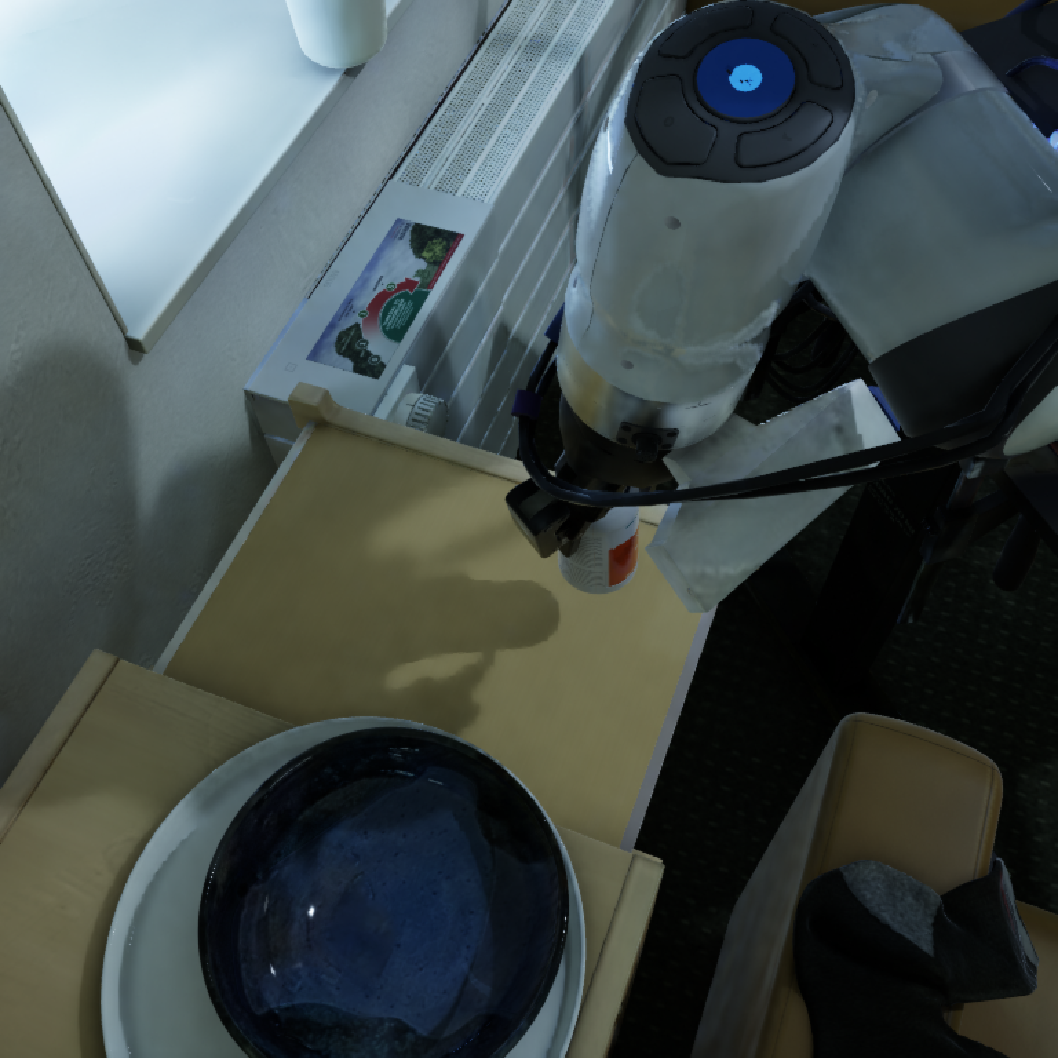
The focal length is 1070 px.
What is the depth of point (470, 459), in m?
0.824
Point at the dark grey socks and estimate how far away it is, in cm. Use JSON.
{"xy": [869, 911], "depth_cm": 61.4}
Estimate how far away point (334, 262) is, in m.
1.067
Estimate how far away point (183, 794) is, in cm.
65.6
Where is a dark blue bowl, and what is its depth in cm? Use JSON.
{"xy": [420, 834], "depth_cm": 61.4}
